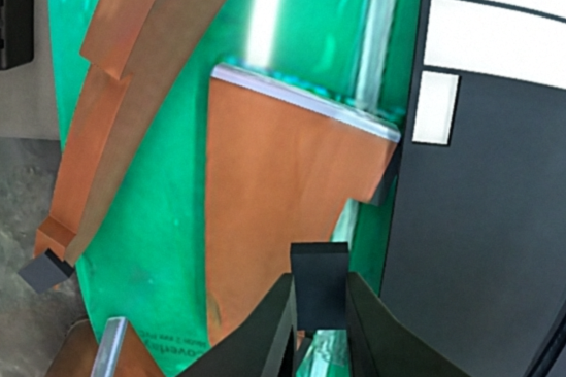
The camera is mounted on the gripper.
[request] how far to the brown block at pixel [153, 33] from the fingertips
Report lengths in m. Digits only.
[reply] 0.085
